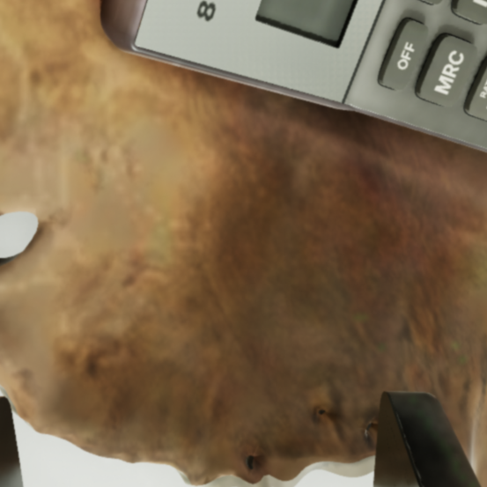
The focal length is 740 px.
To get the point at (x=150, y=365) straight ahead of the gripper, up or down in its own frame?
down

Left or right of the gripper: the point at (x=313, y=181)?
right

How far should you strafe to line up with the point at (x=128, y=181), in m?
left: 0.015 meters

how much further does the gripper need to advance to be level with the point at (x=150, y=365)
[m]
0.040 meters

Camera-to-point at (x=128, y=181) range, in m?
0.136 meters

